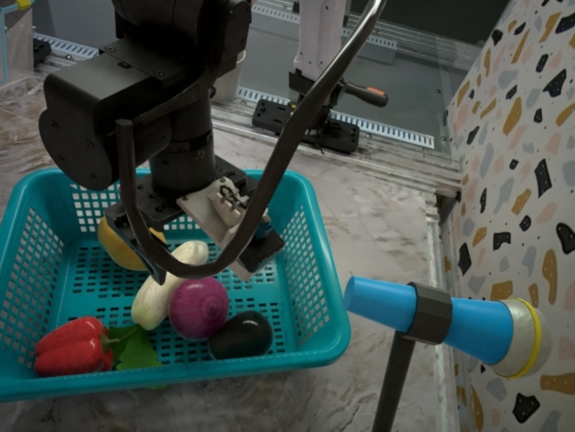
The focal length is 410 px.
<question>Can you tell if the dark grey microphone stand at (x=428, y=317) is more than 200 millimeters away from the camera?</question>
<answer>yes</answer>
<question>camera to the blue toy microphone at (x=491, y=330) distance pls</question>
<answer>The camera is separated from the blue toy microphone at (x=491, y=330) by 246 millimeters.</answer>
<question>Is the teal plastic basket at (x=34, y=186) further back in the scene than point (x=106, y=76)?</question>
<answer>yes</answer>
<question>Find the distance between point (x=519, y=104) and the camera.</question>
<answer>Along the camera's viewing axis, point (x=519, y=104) is 653 millimeters out.</answer>
